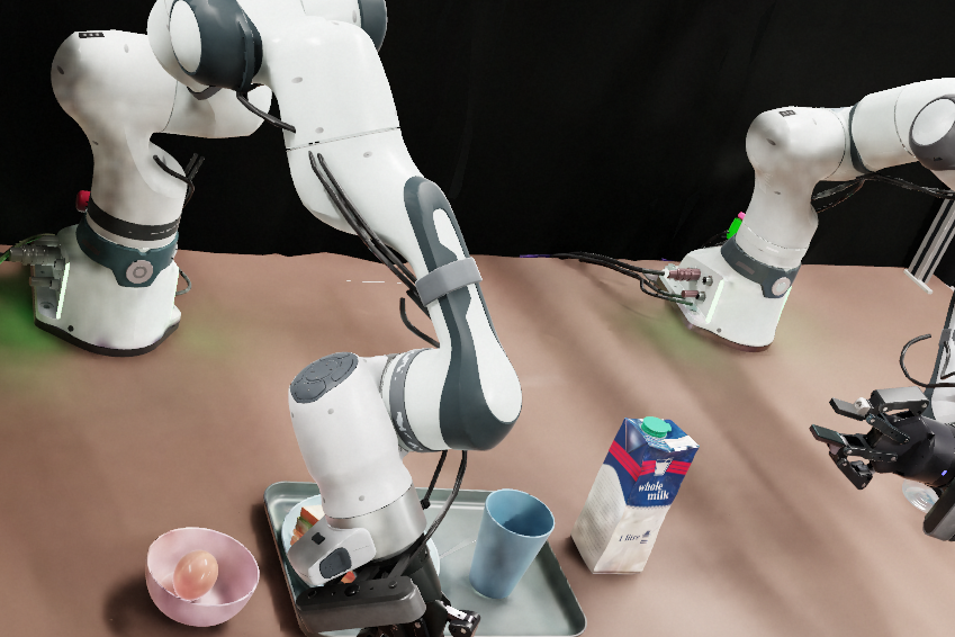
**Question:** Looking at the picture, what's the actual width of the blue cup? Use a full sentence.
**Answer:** The breadth of the blue cup is about 0.07 m.

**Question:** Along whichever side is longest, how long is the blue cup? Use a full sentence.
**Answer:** The object referred to as the blue cup is roughly 0.12 m long.

